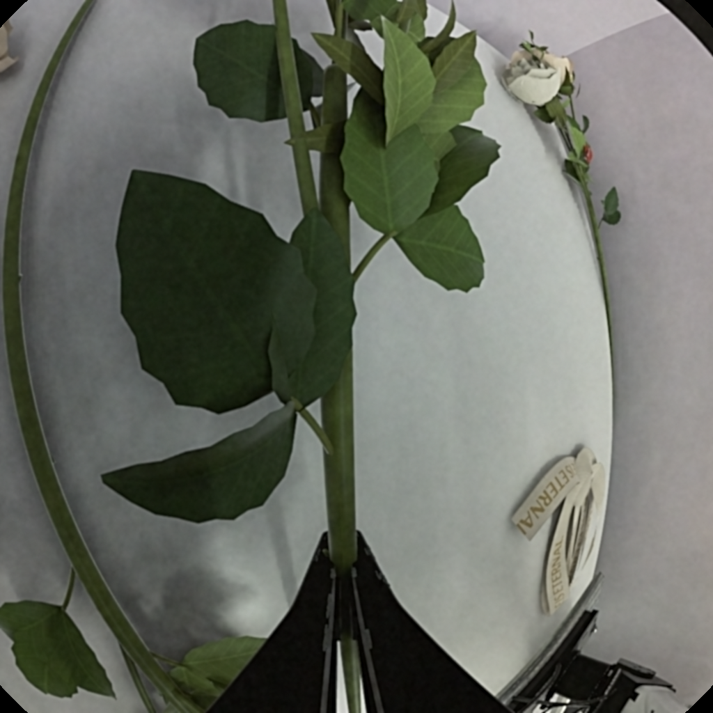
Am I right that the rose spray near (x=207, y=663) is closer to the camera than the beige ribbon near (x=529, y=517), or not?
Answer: yes
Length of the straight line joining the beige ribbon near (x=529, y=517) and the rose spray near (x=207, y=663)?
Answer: 19.5 cm
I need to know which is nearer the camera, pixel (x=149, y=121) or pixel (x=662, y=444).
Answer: pixel (x=149, y=121)
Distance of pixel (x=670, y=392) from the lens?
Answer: 27.8 cm
